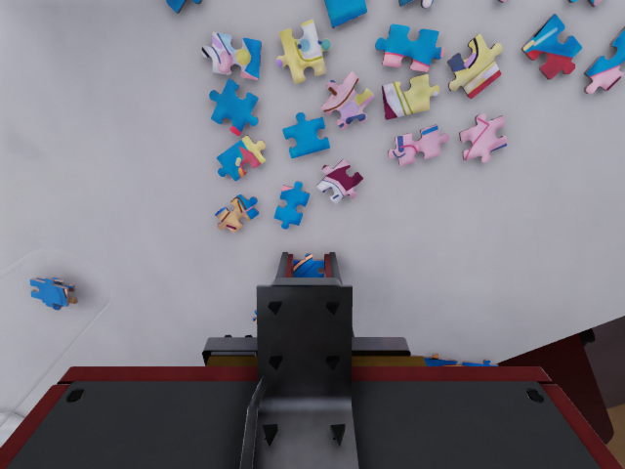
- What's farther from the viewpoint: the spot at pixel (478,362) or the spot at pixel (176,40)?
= spot at pixel (478,362)
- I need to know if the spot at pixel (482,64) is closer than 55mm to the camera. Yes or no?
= No
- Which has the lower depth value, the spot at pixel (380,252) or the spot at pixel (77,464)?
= spot at pixel (77,464)
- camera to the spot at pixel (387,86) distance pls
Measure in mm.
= 131
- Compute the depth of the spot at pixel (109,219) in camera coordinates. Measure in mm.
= 167
